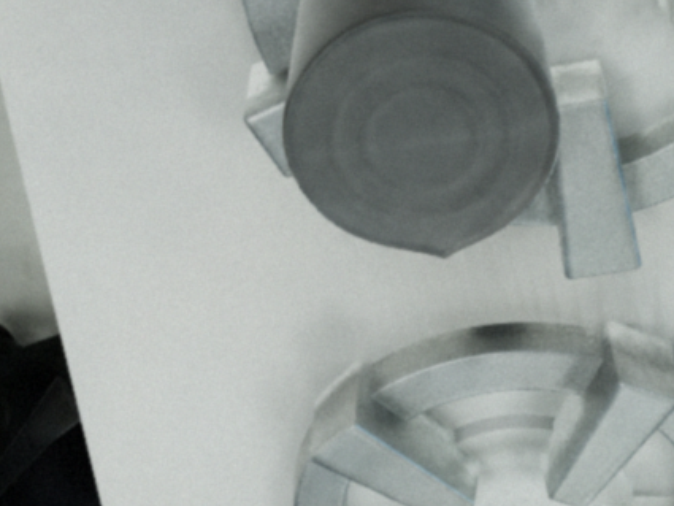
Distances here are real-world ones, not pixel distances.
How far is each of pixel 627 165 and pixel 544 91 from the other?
100 millimetres

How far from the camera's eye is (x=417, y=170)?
0.642 ft

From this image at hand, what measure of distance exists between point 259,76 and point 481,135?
94 millimetres

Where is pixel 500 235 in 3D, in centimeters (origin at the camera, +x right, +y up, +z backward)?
(4.1, 0.4, -30.6)

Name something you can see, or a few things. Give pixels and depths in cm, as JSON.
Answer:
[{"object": "grey cylinder", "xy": [452, 122], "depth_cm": 19.0}]

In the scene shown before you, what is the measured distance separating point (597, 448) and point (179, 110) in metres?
0.136

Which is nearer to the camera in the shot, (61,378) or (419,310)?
(419,310)

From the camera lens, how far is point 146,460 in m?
0.361

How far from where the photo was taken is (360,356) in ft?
1.091

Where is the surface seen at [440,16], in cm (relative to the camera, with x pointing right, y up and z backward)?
(1.5, 3.4, -17.9)

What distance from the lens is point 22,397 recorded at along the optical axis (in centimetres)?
86.0

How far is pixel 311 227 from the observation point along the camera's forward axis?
1.011 ft

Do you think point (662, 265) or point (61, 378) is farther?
point (61, 378)

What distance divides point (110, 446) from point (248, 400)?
4.5 cm

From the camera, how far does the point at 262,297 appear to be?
0.322 m

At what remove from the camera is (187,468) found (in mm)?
362

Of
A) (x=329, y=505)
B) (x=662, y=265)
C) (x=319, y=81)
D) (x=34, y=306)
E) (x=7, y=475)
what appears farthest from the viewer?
(x=34, y=306)

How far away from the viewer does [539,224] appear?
0.953ft
